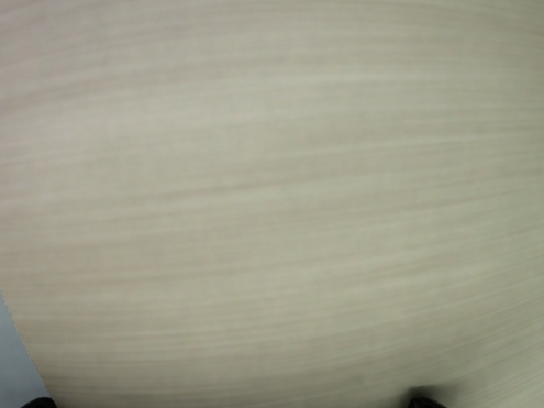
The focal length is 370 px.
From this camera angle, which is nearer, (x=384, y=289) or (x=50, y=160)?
(x=50, y=160)

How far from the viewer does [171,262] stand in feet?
0.245

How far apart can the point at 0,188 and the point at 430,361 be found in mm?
124

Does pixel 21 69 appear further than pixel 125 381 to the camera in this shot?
No

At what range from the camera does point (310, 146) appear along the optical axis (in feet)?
0.234

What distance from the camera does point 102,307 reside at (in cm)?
7.6

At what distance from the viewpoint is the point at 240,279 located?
7.8cm

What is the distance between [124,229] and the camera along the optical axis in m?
0.071

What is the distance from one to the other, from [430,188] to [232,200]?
4.5 cm

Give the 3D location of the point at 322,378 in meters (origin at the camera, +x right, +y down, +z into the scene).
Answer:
(0.015, 0.048, 0.093)

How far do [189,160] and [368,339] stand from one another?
6.5 centimetres

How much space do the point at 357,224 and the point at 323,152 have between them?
1.8 centimetres

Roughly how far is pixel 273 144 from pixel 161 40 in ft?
0.096

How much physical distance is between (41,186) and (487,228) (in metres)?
0.107

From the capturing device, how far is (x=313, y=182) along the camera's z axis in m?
0.074

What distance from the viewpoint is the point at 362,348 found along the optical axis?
9.1cm

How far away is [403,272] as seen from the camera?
0.085m

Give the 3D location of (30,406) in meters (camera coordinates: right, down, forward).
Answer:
(-0.069, 0.061, 0.079)

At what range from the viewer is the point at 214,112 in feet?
0.217

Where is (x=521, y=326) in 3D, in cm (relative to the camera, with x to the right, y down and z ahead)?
(8.8, 4.3, 10.3)
